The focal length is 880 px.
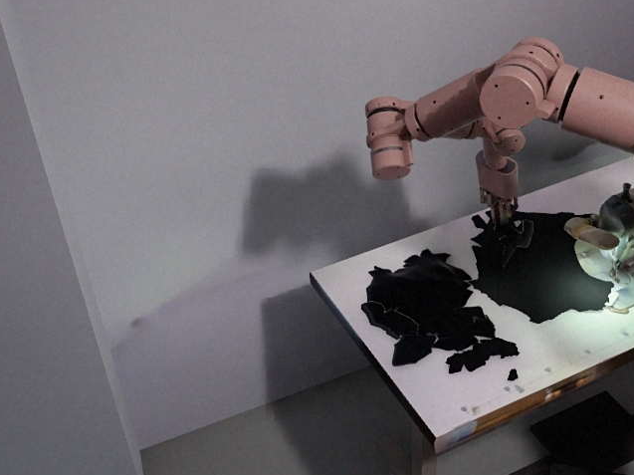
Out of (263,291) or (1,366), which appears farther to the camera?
(263,291)

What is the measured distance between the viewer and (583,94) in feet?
3.906

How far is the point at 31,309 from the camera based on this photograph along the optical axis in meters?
1.926

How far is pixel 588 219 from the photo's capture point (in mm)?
1904

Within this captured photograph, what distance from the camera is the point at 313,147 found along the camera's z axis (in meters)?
2.234

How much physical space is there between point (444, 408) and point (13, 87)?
3.250 feet

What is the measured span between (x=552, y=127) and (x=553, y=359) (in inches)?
38.58

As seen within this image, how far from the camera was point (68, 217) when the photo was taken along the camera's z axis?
1.969 m

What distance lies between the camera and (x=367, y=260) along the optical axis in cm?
203.8

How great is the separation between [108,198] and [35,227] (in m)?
0.312

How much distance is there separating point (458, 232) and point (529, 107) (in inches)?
36.05

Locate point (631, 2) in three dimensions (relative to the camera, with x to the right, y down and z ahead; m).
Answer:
(0.860, -0.643, 2.384)

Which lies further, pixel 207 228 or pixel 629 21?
pixel 629 21

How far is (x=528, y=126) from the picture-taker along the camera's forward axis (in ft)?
8.178

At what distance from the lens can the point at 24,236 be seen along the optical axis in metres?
1.803

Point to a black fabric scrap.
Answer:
(441, 330)

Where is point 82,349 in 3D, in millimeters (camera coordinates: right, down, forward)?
(-528, 251, 2004)

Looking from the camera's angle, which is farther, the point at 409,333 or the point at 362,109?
the point at 362,109
